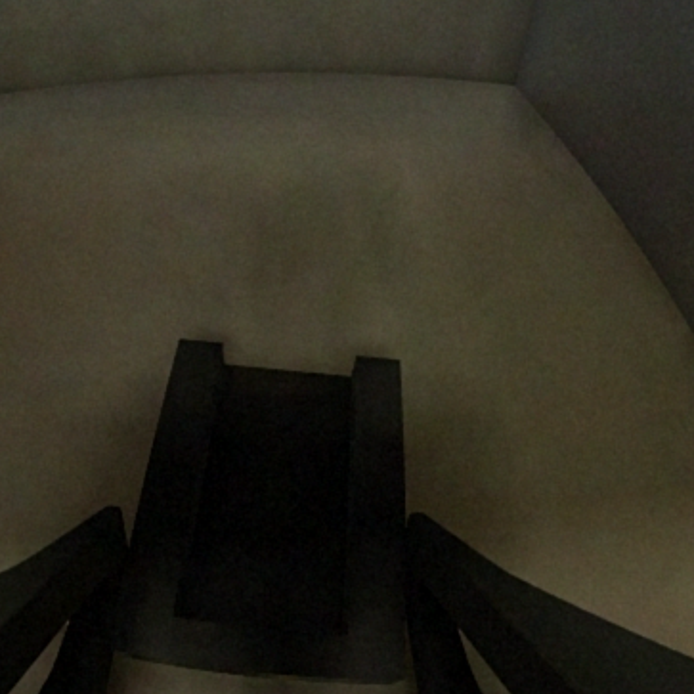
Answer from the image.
(1) Report the depth value at the spot at (478, 354).
1) 16.5 cm
2) 31.8 cm
Solution: 1
(2) Report the depth value at the black cradle near (222, 553).
1) 11.4 cm
2) 8.1 cm
Solution: 1
(3) Report the depth value at the spot at (551, 444).
1) 6.9 cm
2) 31.5 cm
3) 14.8 cm
4) 3.2 cm
Solution: 3
